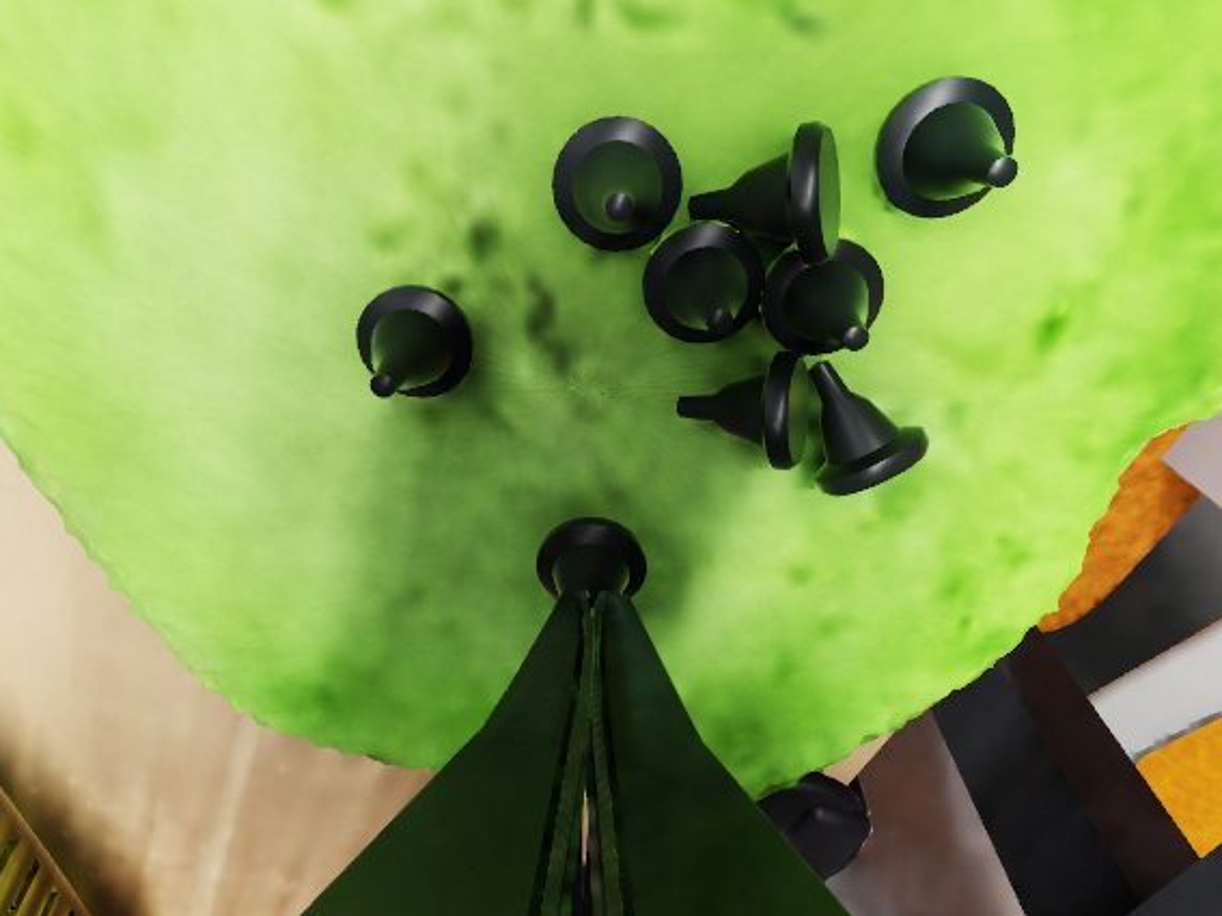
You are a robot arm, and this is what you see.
Input: Who's farther from the camera here, the black cap at (602, 539) or the black funnel-shaped cone at (606, 192)?
1: the black funnel-shaped cone 2: the black cap
Output: 2
Input: Please work out how wide the black funnel-shaped cone at (606, 192) is. (in millimetres)
Output: 16 mm
